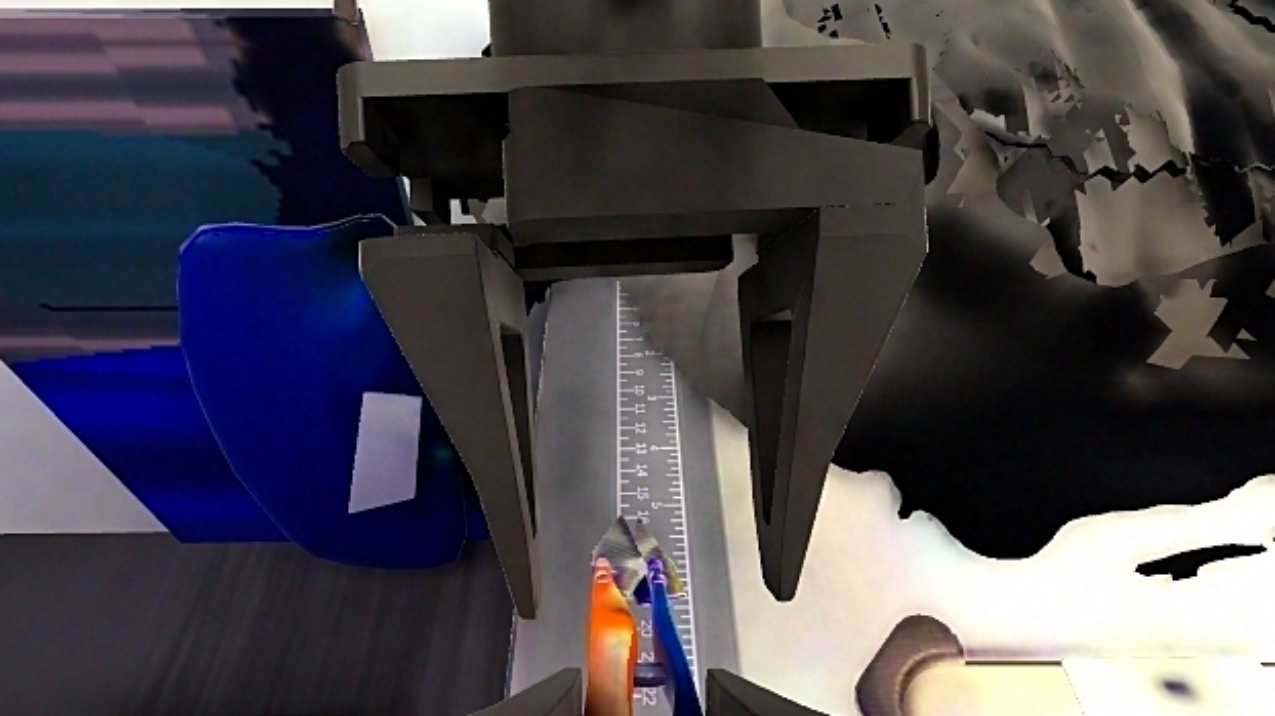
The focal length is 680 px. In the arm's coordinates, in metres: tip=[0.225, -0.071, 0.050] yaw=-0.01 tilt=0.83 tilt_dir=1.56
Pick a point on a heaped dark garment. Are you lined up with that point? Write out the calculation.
Heaped dark garment: at (1095, 3)
Spot straight below the gripper: below the image
Offset right in the image ≈ 0.234 m
Offset up in the image ≈ 0.338 m
Image right, in the arm's axes = (cos(yaw), sin(yaw)) = (cos(-0.01), sin(-0.01)) = (1.000, -0.010)
Image up, in the arm's axes = (-sin(yaw), cos(yaw)) = (0.010, 1.000)
Move = offset right * image right + offset up * image up = 0.234 * (1.000, -0.010) + 0.338 * (0.010, 1.000) = (0.237, 0.336) m
Goal = tip + move = (0.225, -0.071) + (0.237, 0.336) = (0.462, 0.265) m
Distance to move = sqrt(0.237^2 + 0.336^2) = 0.411 m
Lined up (within 0.02 m)? 0.411 >= 0.02, so no
